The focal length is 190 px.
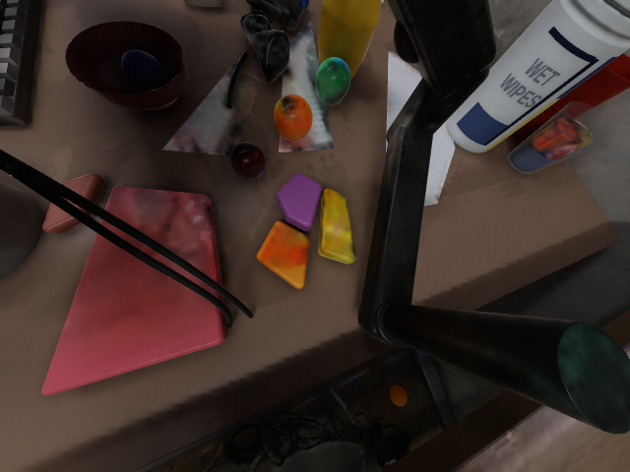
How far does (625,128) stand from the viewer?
0.336m

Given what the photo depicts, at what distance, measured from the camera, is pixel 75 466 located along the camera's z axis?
0.552 ft

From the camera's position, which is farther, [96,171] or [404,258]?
[96,171]

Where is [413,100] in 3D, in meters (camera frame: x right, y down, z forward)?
(0.108, -0.148, 0.209)

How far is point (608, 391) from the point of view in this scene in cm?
6.6

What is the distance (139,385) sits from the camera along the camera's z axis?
190mm

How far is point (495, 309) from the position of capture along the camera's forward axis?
0.614 meters

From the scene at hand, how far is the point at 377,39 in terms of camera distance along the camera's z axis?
1.356 feet

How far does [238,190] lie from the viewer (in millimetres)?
265

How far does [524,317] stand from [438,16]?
0.669ft

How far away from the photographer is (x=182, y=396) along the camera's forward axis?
0.635 ft

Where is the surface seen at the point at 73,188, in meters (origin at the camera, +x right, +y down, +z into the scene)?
(-0.275, -0.054, 0.218)

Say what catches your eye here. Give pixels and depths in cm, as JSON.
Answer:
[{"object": "purple pentagonal block", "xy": [298, 205], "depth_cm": 24.6}, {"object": "yellow block", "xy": [334, 212], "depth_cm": 25.1}, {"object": "clear cup", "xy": [535, 149], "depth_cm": 33.0}, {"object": "orange block", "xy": [290, 265], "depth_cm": 22.8}, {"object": "dark blue ball", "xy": [134, 67], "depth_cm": 23.8}]

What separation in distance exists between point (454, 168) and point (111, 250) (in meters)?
0.503

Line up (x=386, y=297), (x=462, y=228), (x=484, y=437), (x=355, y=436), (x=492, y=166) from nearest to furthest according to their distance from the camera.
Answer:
(x=484, y=437) < (x=386, y=297) < (x=462, y=228) < (x=492, y=166) < (x=355, y=436)

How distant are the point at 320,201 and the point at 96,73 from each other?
0.337m

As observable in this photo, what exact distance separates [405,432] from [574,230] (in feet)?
3.510

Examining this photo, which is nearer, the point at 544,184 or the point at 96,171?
the point at 96,171
